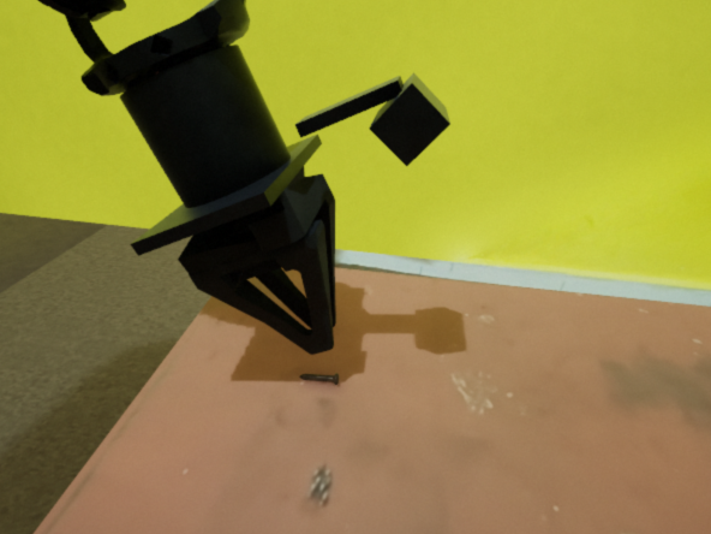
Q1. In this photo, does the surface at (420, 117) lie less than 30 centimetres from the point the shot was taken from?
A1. yes

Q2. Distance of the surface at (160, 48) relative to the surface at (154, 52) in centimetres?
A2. 0.3 centimetres

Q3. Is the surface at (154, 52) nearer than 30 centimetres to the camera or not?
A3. yes

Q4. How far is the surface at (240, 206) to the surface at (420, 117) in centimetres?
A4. 7.9 centimetres

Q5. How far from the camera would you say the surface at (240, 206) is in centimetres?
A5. 17.6 centimetres

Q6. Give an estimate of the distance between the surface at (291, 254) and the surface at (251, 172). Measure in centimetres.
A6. 4.0 centimetres

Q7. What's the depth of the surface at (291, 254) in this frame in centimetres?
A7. 20.3 centimetres

